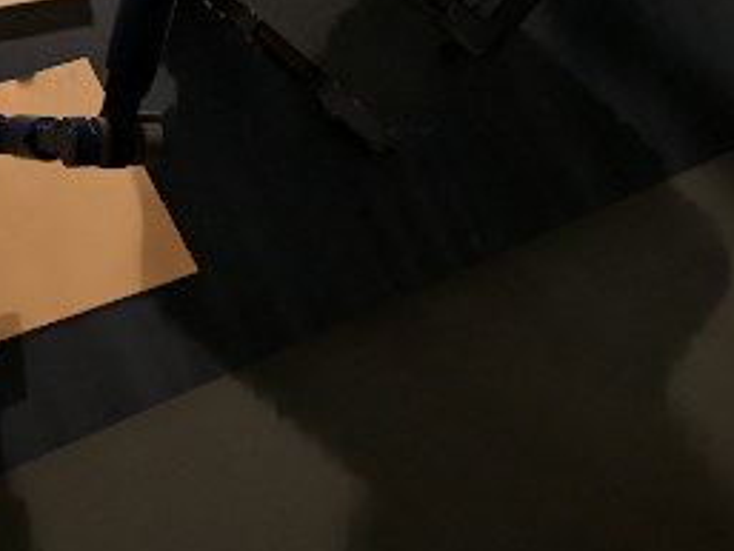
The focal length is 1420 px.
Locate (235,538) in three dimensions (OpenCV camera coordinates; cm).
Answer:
(-20.6, 41.1, 220.3)

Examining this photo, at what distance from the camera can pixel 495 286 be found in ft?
7.84

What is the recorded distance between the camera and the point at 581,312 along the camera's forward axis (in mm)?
2417

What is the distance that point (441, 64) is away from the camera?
6.742 feet

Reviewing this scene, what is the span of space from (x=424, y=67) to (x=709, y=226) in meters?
0.73

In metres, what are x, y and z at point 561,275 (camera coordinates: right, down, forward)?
(0.331, 0.001, 2.422)

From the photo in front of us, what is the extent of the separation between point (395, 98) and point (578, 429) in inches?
27.16

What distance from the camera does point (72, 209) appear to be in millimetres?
2244

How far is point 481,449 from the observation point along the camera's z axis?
7.631ft

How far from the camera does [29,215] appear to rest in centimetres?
222.6

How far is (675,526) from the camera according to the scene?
237.8 cm

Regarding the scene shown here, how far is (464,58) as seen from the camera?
206.5 centimetres

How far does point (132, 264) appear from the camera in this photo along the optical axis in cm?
224.8

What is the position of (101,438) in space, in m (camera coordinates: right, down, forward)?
(-0.410, 0.252, 2.188)
